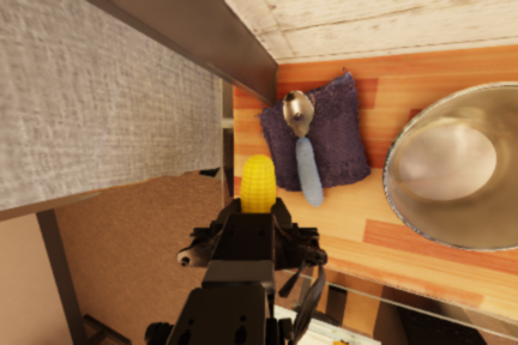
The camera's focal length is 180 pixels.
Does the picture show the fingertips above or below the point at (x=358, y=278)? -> Above.
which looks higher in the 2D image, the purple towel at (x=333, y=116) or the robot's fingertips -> The purple towel at (x=333, y=116).
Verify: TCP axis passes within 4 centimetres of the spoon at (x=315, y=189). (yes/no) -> No.
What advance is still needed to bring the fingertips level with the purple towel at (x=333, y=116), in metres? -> Roughly 0.032 metres.
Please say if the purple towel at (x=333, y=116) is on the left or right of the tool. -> Right.
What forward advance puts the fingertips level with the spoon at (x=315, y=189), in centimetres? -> Roughly 2.2 centimetres.
